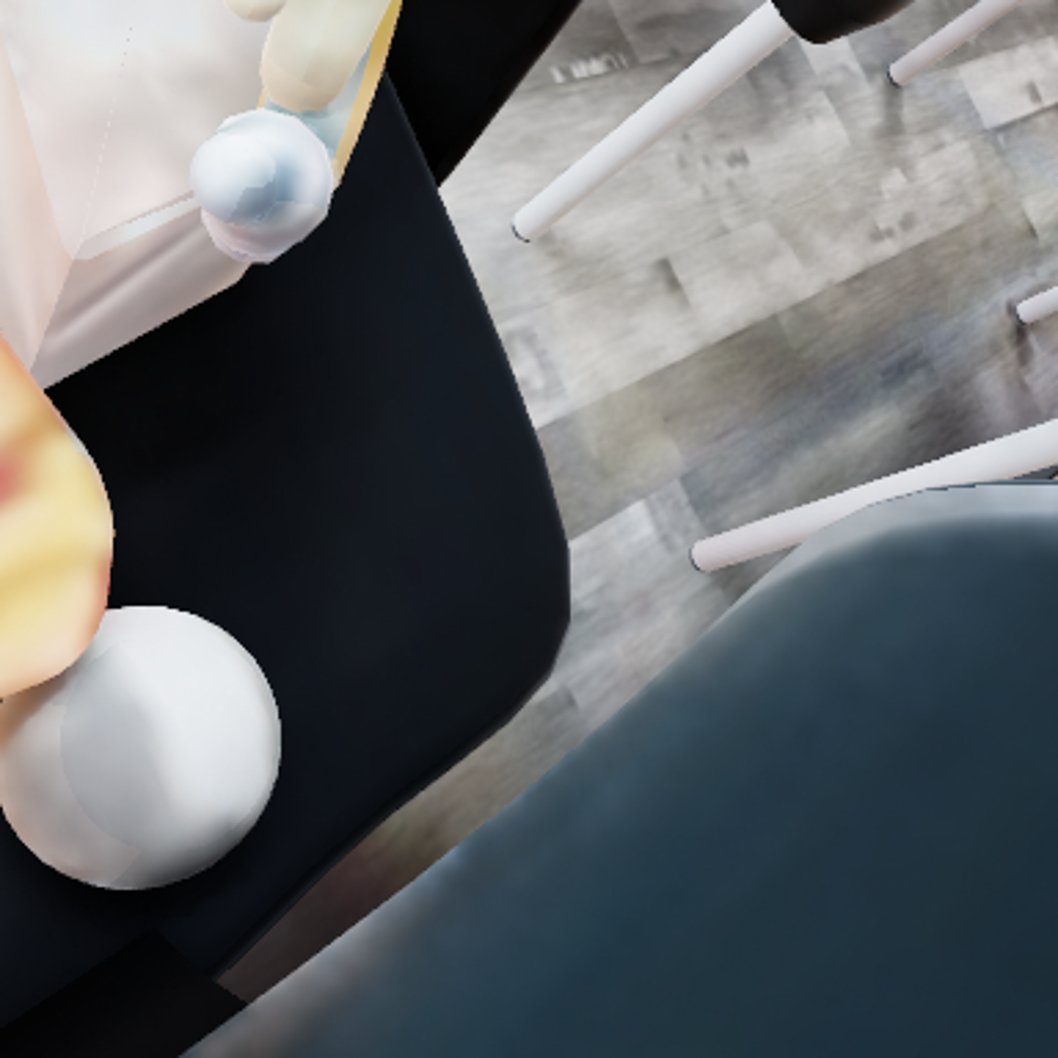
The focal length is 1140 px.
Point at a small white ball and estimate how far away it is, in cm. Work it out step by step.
Location: (97, 778)
Endpoints: (28, 848), (252, 660)
Span in pixels = √((252 - 28)² + (848 - 660)²) = 292 px
Physical span ≈ 6.7 cm
Depth = focal length × physical span / span in pixels = 1140 × 6.7 / 292 = 26.2 cm
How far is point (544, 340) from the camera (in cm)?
103.7
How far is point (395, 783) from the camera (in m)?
0.36
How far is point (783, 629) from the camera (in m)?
0.24
